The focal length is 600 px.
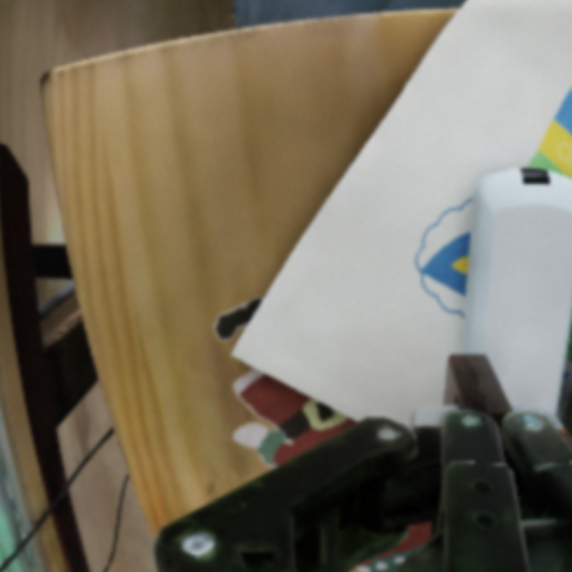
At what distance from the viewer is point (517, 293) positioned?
18.6 cm

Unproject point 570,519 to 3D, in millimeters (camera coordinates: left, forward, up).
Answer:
(-45, 82, -37)

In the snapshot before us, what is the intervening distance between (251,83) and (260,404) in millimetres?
123

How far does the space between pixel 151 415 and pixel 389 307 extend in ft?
0.36

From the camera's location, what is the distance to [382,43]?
0.628 feet

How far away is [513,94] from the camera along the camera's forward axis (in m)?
0.18

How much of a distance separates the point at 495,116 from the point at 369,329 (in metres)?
0.09

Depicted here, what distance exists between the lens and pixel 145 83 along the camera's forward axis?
205mm

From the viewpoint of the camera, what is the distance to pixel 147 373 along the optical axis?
239 millimetres

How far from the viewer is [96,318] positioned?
0.23m

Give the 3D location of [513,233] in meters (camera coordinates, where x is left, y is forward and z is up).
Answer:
(-0.072, 0.180, 0.017)

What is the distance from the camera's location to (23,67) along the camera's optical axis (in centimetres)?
116.1

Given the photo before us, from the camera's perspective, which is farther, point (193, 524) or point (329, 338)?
point (329, 338)

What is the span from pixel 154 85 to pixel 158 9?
1.03 m

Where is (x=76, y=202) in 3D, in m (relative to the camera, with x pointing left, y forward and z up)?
(0.082, 0.221, 0.033)

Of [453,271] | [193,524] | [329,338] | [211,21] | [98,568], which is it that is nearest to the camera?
[193,524]

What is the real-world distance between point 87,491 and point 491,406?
1.53 metres

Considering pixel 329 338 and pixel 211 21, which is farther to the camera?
pixel 211 21

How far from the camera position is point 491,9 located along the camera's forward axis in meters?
0.18

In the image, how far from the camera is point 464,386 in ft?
0.46

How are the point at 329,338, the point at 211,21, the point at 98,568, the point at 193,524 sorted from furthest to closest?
the point at 98,568
the point at 211,21
the point at 329,338
the point at 193,524

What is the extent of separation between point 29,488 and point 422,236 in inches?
20.06

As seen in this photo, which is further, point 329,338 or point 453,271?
point 329,338
